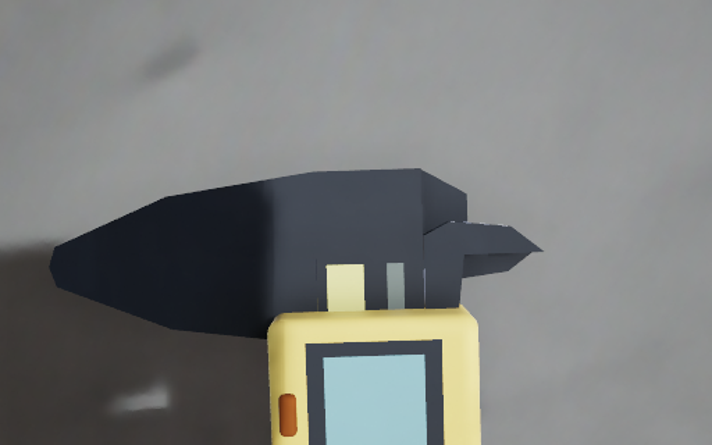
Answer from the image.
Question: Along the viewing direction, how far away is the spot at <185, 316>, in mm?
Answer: The spot at <185, 316> sits about 84 millimeters away.

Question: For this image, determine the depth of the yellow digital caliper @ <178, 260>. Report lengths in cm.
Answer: The depth is 8.4 centimeters.

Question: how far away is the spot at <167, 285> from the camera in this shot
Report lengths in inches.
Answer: Estimated at 3.3 inches.

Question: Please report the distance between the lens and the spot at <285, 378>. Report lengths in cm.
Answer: Roughly 7.8 centimeters.

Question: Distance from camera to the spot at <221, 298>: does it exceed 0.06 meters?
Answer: Yes.

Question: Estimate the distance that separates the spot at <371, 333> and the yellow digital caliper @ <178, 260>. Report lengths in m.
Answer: Straight line: 0.031 meters.

